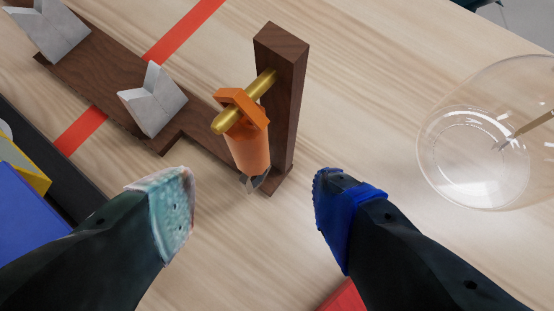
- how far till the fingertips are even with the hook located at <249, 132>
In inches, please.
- approx. 0.4 inches
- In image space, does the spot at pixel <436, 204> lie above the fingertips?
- no
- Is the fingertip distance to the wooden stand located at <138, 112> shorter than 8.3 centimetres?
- no
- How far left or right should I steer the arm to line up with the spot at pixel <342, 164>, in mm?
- 61 millimetres to the right
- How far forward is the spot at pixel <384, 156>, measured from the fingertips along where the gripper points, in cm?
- approx. 11.5 centimetres
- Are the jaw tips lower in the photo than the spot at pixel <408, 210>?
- no
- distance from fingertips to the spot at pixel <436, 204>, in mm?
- approx. 184 millimetres
